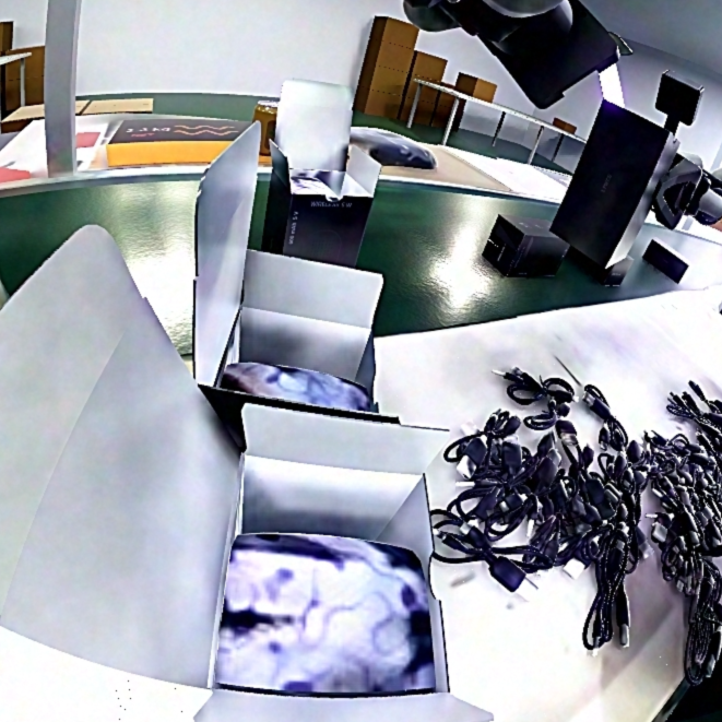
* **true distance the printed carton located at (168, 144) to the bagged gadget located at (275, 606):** 758 mm.
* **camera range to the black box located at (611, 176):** 242 mm.
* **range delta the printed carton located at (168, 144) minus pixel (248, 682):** 539 mm.
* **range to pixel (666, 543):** 244 mm.
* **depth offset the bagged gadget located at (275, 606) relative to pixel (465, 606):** -114 mm.
